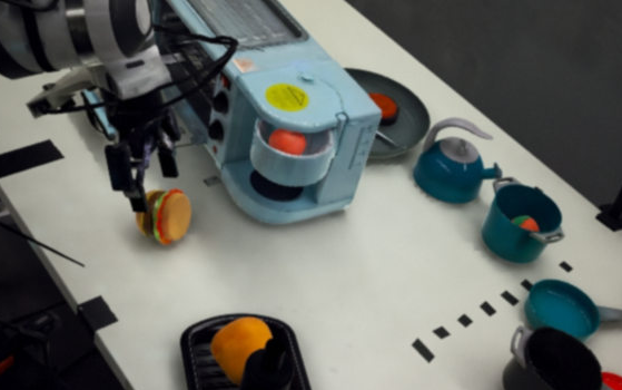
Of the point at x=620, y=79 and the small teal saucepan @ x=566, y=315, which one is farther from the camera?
The point at x=620, y=79
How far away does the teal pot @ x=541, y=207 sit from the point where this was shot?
4.5 feet
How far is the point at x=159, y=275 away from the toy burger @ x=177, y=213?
0.3 feet
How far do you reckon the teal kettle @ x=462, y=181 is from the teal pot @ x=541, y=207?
0.5 feet
